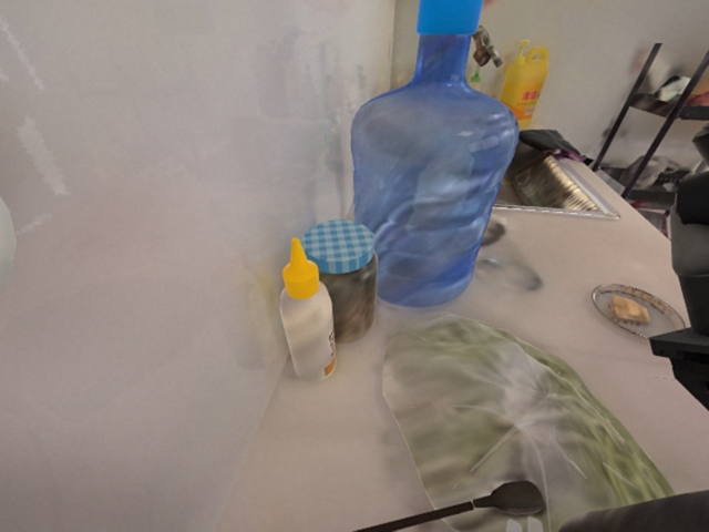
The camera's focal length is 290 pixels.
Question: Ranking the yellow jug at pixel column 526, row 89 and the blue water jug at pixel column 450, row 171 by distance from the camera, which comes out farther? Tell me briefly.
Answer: The yellow jug is further away.

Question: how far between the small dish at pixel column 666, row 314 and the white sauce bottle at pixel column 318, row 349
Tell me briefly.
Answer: It comes to 46.7 centimeters.

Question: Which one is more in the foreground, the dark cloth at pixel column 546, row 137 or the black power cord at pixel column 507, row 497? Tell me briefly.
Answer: The closer one is the black power cord.

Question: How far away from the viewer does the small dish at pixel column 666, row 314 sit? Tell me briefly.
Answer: I'd estimate 39.2 centimeters.

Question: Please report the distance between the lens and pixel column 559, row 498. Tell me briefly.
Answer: It's roughly 20.3 centimeters from the lens.

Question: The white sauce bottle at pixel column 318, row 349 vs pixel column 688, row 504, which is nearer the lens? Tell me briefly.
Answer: Pixel column 688, row 504 is nearer.

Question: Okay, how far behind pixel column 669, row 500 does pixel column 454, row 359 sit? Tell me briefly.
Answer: About 16.4 centimeters further away.

